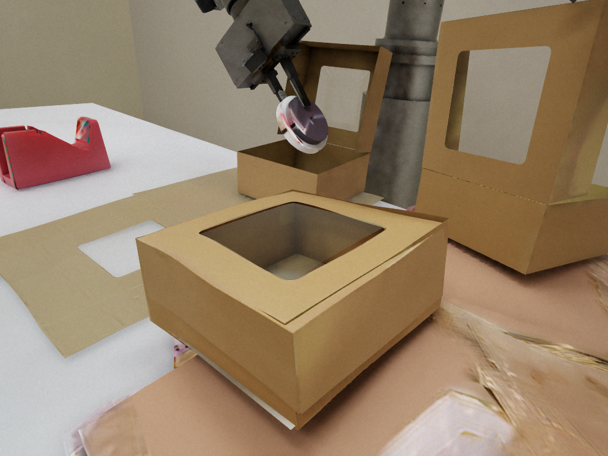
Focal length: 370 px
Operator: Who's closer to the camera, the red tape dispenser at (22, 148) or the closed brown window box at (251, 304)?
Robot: closed brown window box
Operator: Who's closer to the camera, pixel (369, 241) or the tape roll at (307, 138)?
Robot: pixel (369, 241)
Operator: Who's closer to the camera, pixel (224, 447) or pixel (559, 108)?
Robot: pixel (224, 447)
